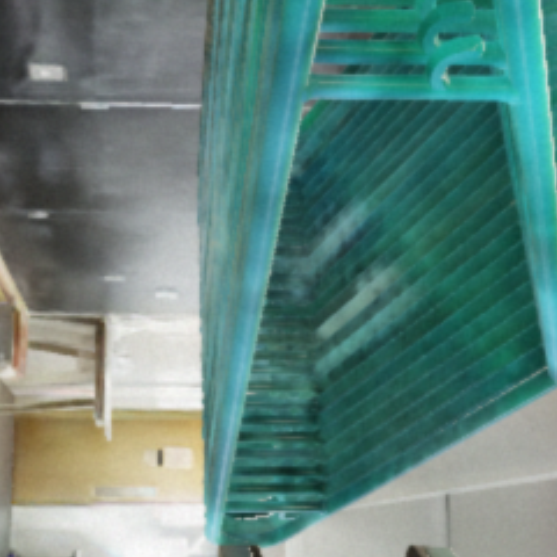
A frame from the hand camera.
Between the point at (532, 333) and the point at (398, 35), the nearer to the camera turns out to be the point at (532, 333).
Looking through the camera, the point at (437, 61) is about 23.5 cm away.
The point at (275, 395) is at a depth of 53.2 cm.
The point at (418, 449) has a depth from the camera of 43.7 cm.
A straight line from the point at (251, 539) to the point at (418, 449) would be 14.1 cm long.
